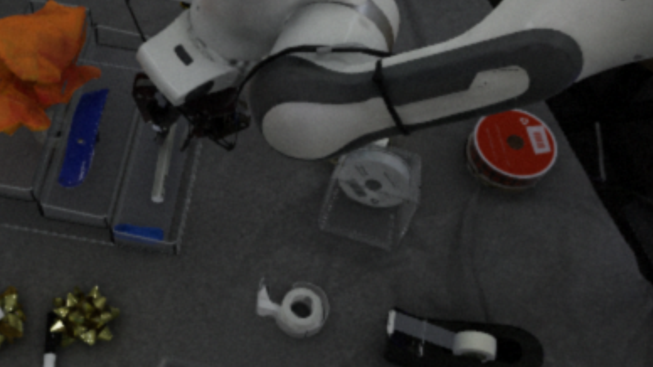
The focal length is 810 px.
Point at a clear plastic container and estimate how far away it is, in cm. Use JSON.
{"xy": [339, 207], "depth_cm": 96.1}
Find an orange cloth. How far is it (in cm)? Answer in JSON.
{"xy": [26, 66], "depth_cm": 88.8}
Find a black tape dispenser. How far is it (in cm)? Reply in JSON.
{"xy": [414, 337], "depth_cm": 84.3}
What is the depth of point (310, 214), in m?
0.958
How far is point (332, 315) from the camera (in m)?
0.899
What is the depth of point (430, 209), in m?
0.968
